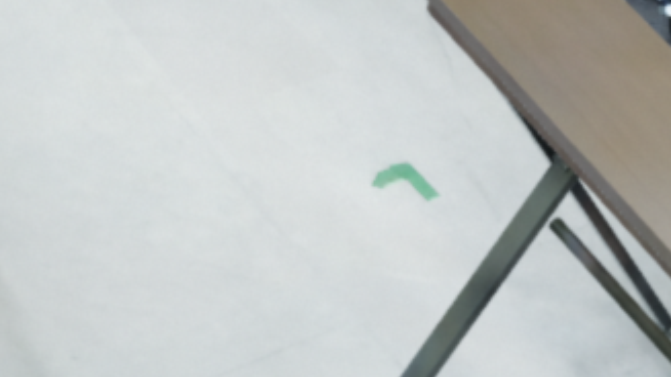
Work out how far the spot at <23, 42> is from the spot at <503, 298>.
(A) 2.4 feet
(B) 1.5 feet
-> (A)
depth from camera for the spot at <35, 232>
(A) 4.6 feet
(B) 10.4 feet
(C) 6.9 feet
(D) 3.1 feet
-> (B)
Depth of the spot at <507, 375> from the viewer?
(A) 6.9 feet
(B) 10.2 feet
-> (B)
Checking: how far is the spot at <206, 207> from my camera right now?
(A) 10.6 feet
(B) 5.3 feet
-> (A)
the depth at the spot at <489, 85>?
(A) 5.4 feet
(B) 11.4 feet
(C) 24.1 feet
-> (B)
